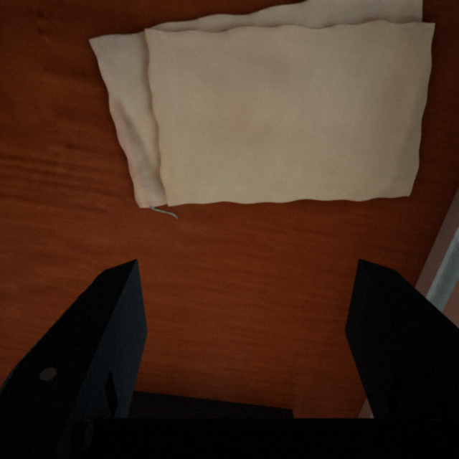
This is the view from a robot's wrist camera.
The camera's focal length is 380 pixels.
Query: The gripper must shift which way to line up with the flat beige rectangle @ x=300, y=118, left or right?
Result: Right.
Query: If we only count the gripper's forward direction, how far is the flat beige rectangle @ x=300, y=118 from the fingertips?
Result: Around 6.9 cm.
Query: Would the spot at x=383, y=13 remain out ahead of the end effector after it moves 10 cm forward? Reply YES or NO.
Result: NO.
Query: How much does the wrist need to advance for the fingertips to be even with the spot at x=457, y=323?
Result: Around 3.7 cm.
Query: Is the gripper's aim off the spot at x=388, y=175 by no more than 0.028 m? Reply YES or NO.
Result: NO.
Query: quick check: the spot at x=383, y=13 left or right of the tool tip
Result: Right.
